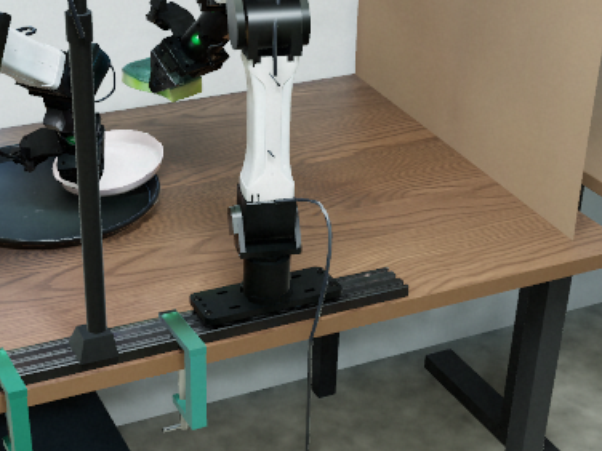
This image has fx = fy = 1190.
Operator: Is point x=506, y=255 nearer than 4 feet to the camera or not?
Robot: no
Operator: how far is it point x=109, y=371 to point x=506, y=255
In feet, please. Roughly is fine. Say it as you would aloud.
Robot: two feet
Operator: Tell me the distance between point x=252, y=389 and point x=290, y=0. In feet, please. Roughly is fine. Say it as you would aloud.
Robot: five feet
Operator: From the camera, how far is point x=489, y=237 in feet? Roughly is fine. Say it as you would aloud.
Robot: six feet
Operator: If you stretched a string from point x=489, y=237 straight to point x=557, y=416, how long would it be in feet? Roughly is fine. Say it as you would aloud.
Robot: three feet
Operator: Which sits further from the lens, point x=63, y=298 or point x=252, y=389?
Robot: point x=252, y=389
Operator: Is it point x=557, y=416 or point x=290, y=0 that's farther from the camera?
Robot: point x=557, y=416
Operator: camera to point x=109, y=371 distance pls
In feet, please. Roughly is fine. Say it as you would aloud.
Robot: five feet
